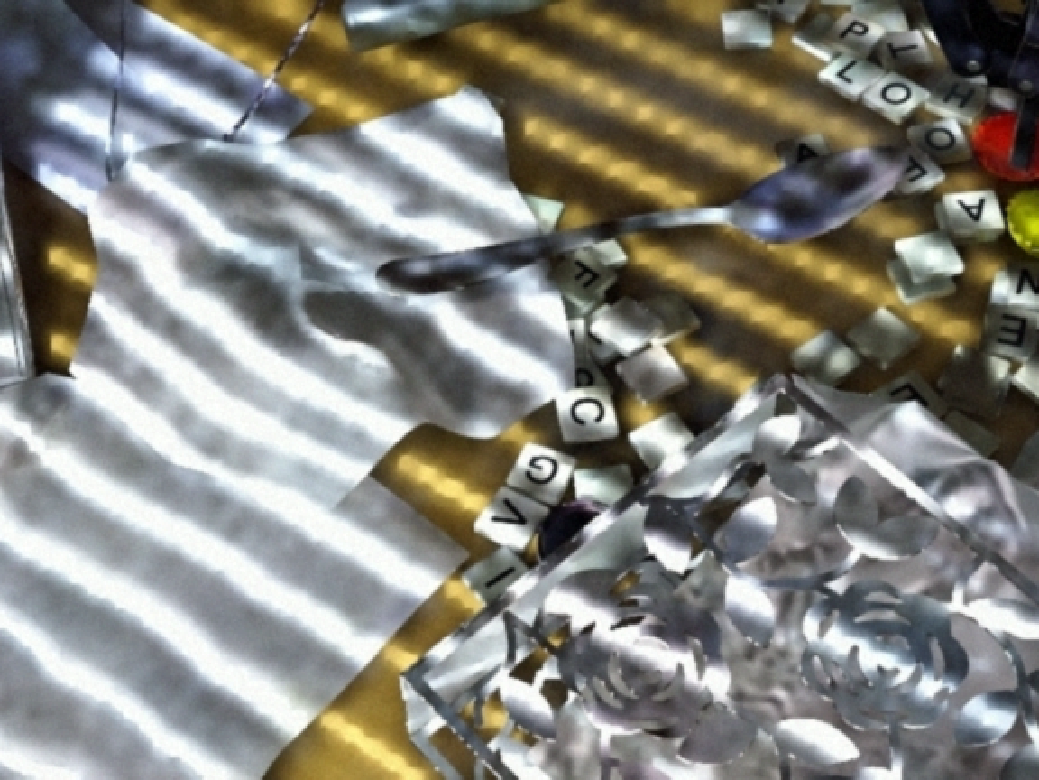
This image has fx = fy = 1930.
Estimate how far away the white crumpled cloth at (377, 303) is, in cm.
68.2
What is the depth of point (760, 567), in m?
0.588
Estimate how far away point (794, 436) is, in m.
0.586
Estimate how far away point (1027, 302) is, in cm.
65.5
